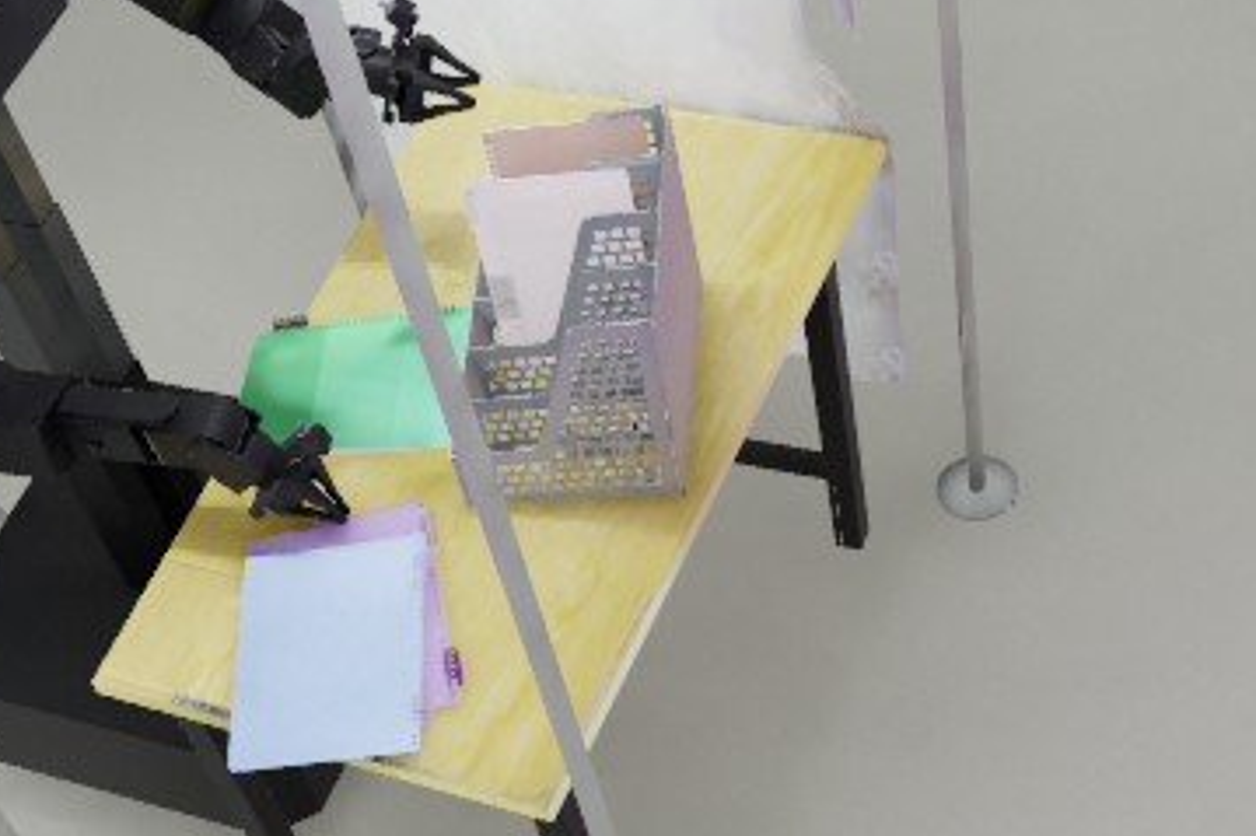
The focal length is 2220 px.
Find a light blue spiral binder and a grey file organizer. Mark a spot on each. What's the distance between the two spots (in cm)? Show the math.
Light blue spiral binder: pixel (316, 641), depth ≈ 245.8 cm
Grey file organizer: pixel (676, 316), depth ≈ 242.5 cm
Offset in the image plane ≈ 53.0 cm
Depth offset = 245.8 - 242.5 = 3.3 cm
Straight-line distance = √(offset in the image plane² + depth offset²) = √(53.0² + 3.3²) = 53.1 cm
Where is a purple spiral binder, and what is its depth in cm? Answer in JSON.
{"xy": [309, 536], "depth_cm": 255.5}
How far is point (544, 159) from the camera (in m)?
2.494
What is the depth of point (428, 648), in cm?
242.4
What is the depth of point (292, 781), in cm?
312.0
